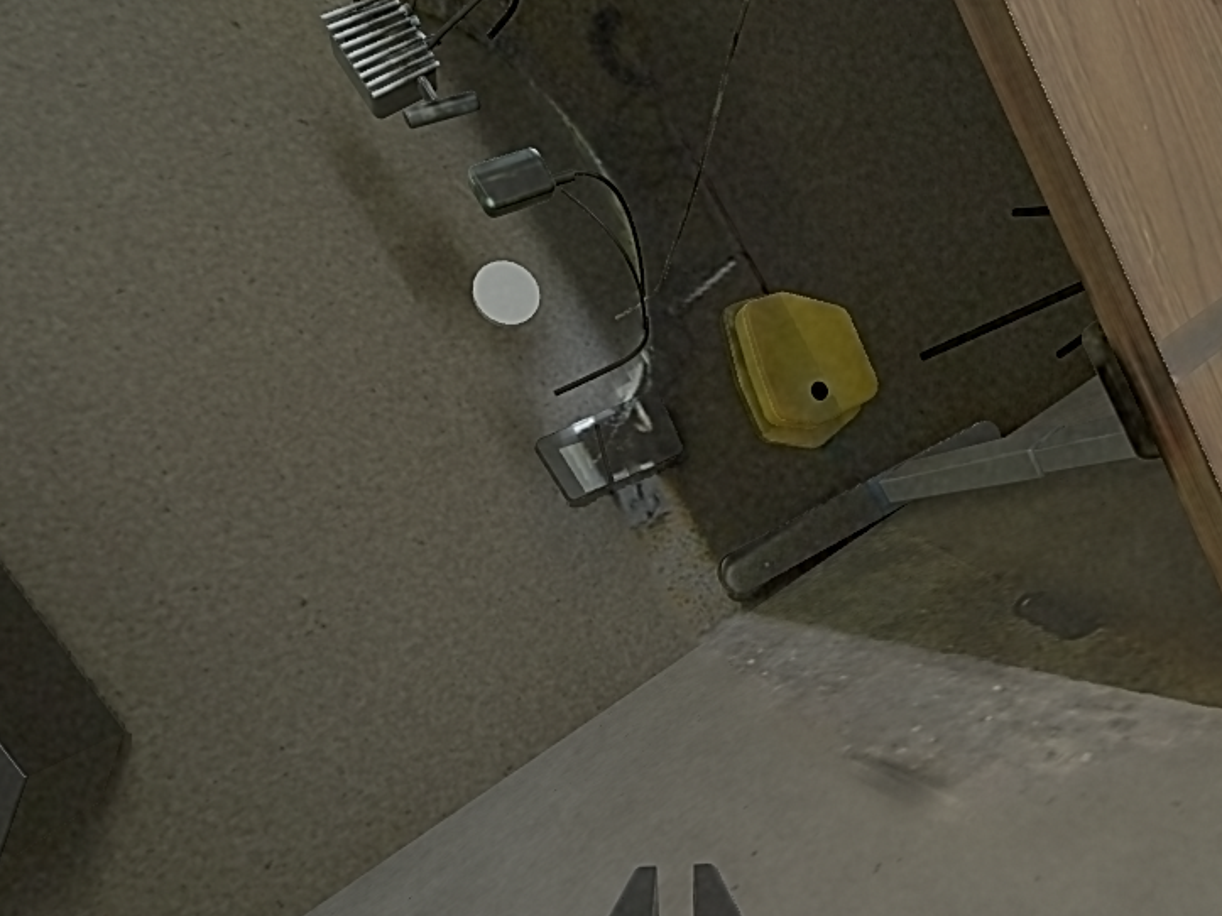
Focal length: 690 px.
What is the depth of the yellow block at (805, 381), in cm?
121.4
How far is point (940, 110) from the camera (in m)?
1.40
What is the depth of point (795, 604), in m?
1.10
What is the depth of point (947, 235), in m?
1.40
